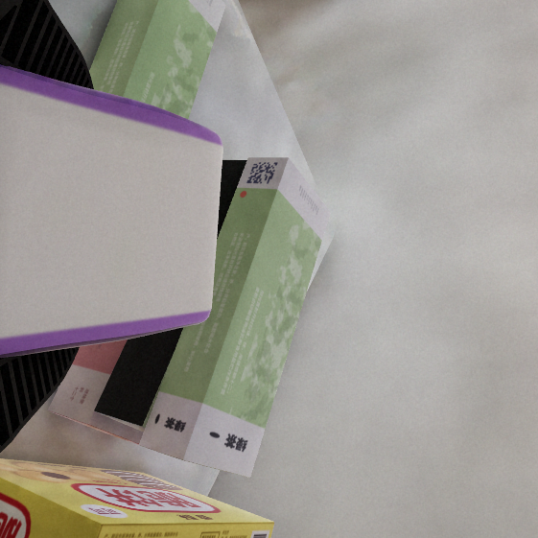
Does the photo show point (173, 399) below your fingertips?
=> Yes.
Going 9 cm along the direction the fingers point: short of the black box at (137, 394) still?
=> Yes.
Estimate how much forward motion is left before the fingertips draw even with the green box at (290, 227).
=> The green box at (290, 227): 20 cm.
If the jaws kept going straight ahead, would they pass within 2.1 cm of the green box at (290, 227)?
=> No.
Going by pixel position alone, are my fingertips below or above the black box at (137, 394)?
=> In the camera image, the fingertips are above the black box at (137, 394).
